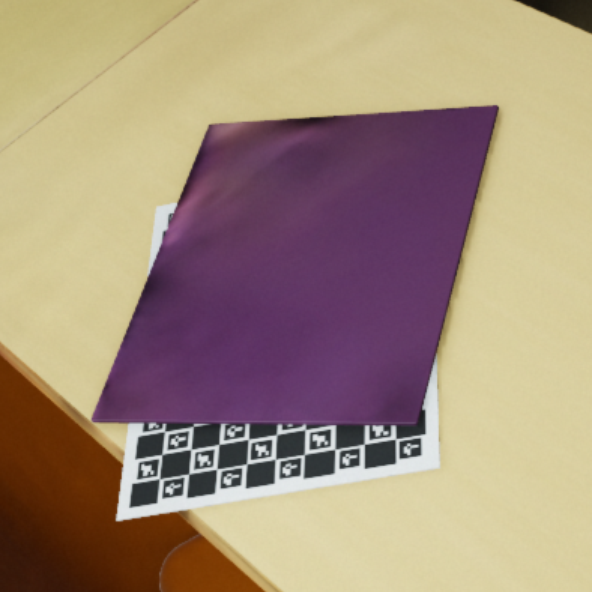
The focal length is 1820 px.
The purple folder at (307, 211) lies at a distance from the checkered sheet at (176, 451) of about 0.7 feet.
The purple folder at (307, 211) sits 4.2 feet from the camera.
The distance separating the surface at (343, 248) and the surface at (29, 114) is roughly 1.2 feet.
